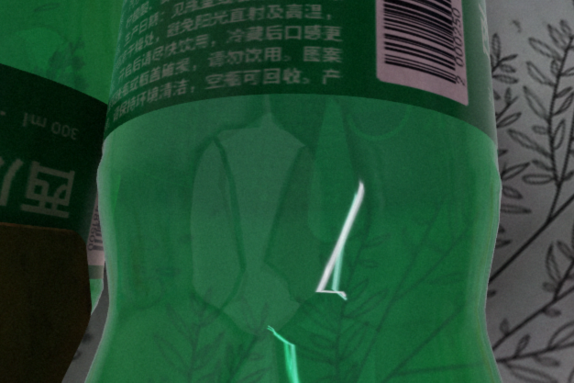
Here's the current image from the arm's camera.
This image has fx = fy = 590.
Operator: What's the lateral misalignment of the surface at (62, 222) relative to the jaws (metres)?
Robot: 0.045 left
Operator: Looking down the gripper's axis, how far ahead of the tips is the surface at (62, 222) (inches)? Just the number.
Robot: 0.3
